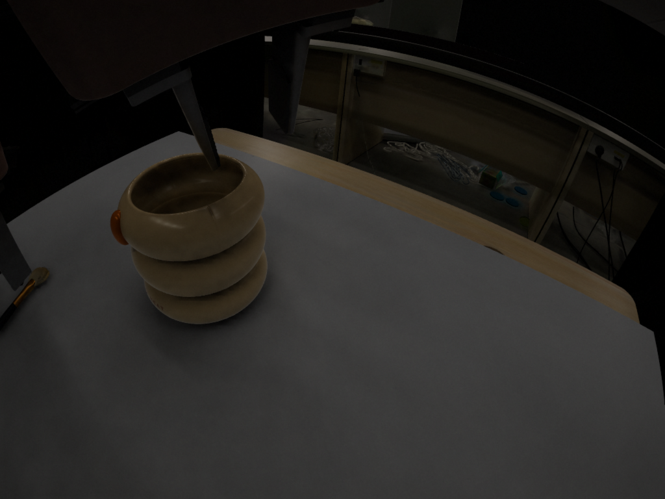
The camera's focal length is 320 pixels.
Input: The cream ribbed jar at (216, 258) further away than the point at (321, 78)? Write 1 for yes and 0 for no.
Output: 0
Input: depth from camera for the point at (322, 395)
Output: approximately 7.6 inches
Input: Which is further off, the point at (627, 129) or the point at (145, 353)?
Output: the point at (627, 129)
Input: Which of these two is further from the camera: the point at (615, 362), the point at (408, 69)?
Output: the point at (408, 69)
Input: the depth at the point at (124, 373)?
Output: approximately 7.2 inches
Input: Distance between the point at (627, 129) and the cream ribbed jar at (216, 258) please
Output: approximately 41.1 inches
